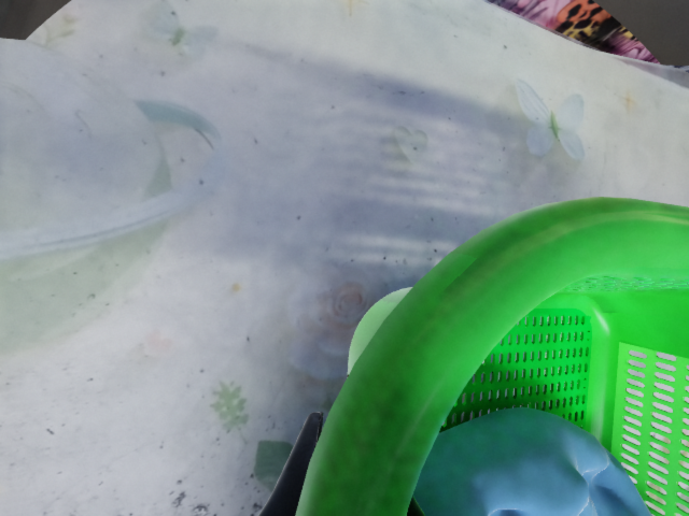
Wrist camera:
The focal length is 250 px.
Q: Checking: how far is the green plastic basket at (591, 244) from my camera right now? Tell me briefly.
A: That's 0.044 m.
Q: Is it the case that the spot at (377, 62) is closer to the camera than the spot at (519, 156)? True or false?
A: True
Q: Give me the depth of the spot at (671, 499). Tell me briefly.
A: About 0.156 m.
Q: Of the spot at (229, 333) and the spot at (387, 47), which one is farther from the camera? Tell me briefly.
A: The spot at (387, 47) lies farther out.
Q: What's the distance from my viewpoint to the spot at (562, 330)? Tell me briefly.
A: 0.175 m, roughly.
Q: The spot at (249, 362) — depth? Tell me briefly.
A: About 0.181 m from the camera.
